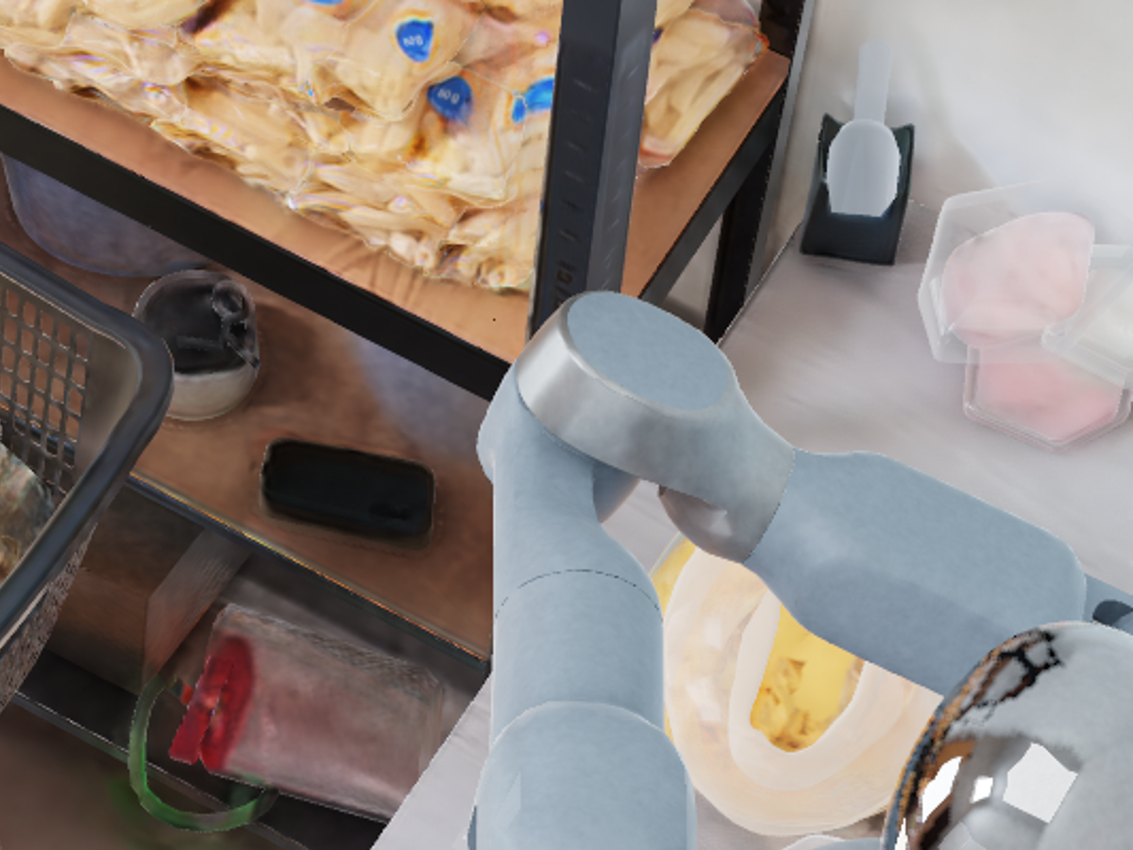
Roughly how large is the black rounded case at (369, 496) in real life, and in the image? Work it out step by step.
Physical size ≈ 11.9 cm
Edge pixels: (259, 474), (433, 509)
Apparent size = √((433 - 259)² + (509 - 474)²) = 177 px
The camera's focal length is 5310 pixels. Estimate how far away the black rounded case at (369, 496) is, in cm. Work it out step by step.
Distance from the camera = focal length × physical size / apparent size = 5310 × 11.9 / 177 = 357.0 cm
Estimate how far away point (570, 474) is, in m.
2.802
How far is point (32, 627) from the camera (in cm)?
334.2
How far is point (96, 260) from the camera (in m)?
3.641
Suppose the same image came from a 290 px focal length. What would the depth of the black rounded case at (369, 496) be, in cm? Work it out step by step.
Distance from the camera = focal length × physical size / apparent size = 290 × 11.9 / 177 = 19.5 cm
